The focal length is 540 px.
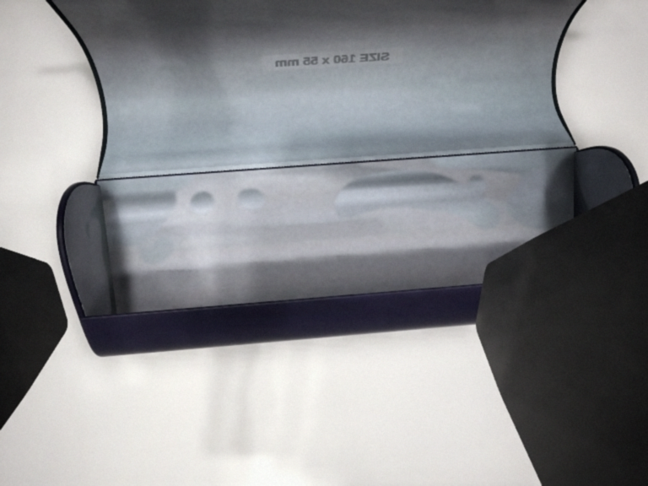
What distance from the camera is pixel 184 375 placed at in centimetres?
19.0

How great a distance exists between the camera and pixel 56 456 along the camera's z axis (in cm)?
18.6

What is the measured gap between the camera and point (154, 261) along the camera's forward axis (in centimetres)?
18.5

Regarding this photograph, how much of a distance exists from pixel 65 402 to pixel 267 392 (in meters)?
0.07

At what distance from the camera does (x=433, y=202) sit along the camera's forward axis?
18.8 cm

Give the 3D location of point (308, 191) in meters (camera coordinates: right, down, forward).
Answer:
(-0.005, -0.017, 0.185)

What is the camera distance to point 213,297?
18.8 cm

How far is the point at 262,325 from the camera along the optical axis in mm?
166

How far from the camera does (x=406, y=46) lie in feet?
0.62

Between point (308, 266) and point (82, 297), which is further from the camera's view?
point (308, 266)

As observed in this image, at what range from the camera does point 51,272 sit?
78 mm

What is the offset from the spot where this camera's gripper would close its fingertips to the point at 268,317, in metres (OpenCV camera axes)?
(-0.009, 0.015, 0.084)

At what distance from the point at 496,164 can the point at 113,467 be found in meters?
0.17

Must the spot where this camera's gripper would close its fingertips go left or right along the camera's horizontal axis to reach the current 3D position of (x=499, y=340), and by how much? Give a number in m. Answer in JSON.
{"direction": "right", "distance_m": 0.031}

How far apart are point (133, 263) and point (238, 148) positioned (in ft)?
0.17

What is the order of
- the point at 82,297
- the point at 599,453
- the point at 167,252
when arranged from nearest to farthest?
1. the point at 599,453
2. the point at 82,297
3. the point at 167,252

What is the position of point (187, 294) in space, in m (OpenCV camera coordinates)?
(-0.047, 0.018, 0.187)

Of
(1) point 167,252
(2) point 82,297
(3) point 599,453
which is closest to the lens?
(3) point 599,453

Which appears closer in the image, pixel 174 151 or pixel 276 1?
pixel 276 1

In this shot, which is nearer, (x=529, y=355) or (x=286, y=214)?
(x=529, y=355)

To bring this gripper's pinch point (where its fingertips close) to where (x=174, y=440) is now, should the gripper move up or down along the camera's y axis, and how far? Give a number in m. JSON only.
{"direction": "down", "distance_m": 0.061}

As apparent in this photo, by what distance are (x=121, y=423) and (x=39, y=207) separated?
8.1cm

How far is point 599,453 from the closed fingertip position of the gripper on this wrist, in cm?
4.7

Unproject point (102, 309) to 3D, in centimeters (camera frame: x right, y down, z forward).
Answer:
(-7.1, 2.1, 17.3)

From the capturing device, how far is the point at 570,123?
0.20m

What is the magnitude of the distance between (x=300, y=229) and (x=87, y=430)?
0.10 metres

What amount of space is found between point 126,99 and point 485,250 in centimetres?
13.7
